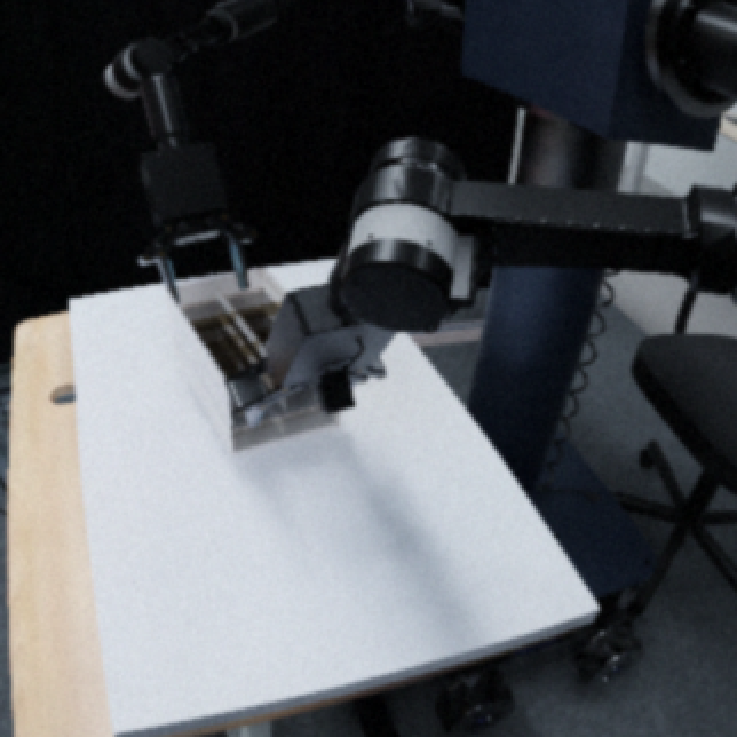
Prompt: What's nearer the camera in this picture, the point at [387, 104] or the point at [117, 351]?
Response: the point at [117, 351]

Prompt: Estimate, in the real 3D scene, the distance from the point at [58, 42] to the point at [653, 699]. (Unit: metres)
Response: approximately 2.07m

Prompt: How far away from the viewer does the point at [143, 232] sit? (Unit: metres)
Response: approximately 1.91m

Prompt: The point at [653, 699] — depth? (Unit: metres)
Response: approximately 1.21m

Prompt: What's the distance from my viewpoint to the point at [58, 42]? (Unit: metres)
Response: approximately 1.50m

